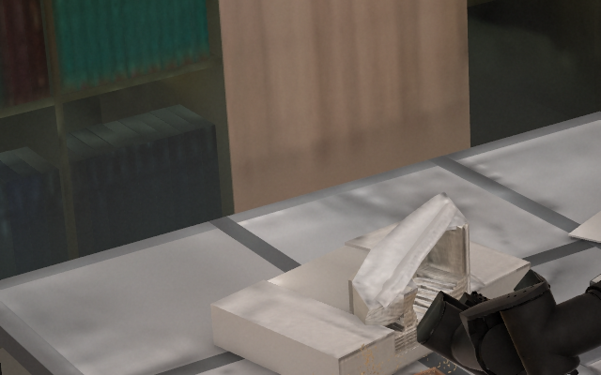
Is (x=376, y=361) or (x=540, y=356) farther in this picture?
(x=376, y=361)

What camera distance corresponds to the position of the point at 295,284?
13.037 feet

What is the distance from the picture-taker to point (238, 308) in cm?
387.2

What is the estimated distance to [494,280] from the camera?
3.930 metres

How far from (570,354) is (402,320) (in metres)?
1.015

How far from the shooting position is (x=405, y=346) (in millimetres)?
3789

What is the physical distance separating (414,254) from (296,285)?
0.949ft

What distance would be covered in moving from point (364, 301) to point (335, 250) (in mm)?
369

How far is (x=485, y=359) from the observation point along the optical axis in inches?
111.64

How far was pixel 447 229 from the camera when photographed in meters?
3.843

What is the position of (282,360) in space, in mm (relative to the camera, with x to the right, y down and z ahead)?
(-34, 326, 3784)

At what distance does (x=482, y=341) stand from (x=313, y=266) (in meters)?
1.234

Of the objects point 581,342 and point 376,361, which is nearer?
point 581,342

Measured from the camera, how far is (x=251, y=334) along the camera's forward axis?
3.831 meters

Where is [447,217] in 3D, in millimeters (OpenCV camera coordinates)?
(281, 57, 3848)

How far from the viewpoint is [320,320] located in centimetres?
380.7

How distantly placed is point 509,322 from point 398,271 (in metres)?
1.007

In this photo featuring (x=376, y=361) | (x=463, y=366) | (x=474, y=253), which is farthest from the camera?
(x=474, y=253)

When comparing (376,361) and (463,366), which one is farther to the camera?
(376,361)

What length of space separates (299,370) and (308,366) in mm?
33

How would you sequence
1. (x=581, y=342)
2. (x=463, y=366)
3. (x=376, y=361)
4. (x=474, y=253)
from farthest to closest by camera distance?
(x=474, y=253) → (x=376, y=361) → (x=463, y=366) → (x=581, y=342)

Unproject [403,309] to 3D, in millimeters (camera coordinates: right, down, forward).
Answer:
(192, 229, 3757)

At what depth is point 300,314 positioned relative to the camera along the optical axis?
383.4 centimetres
